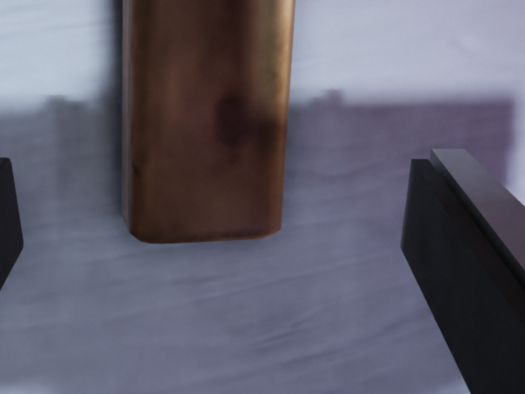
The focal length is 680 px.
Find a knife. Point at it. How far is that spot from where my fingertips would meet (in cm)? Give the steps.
Where the fingertips would meet: at (212, 201), depth ≈ 8.5 cm
Knife: at (185, 170), depth ≈ 12.7 cm
Ahead = object depth − fingertip depth = 12.7 − 8.5 = 4.2 cm
Right of the fingertips ≈ -0.7 cm
Down from the fingertips ≈ -0.7 cm
Distance = √(ahead² + right² + down²) = √(4.2² + (-0.7)² + (-0.7)²) = 4.3 cm
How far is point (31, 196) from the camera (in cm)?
14.3
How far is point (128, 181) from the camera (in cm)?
13.2
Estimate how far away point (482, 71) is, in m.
0.17
